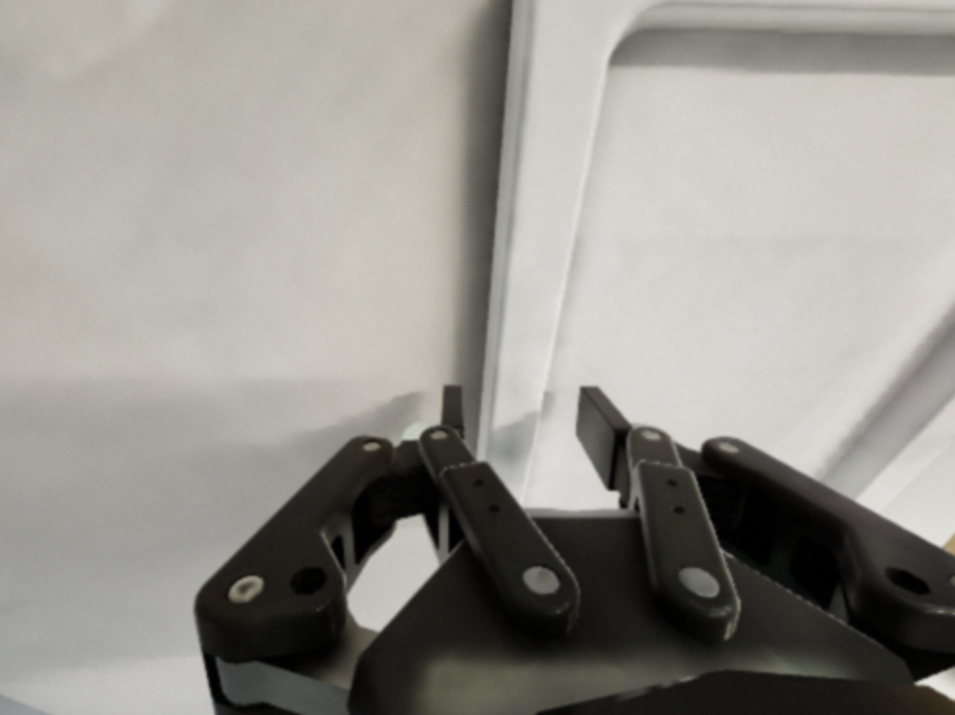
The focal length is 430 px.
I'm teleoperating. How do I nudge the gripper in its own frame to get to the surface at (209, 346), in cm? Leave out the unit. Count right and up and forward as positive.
-12.2, 2.4, 0.8

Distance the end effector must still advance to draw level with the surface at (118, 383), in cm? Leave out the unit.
1.4

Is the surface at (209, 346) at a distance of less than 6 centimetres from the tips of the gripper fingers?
no

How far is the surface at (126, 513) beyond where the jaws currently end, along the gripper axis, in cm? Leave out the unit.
4.6

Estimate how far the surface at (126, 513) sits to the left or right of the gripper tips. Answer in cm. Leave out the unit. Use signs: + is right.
-20.4

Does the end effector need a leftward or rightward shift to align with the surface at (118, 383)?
left

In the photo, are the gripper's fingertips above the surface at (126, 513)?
yes

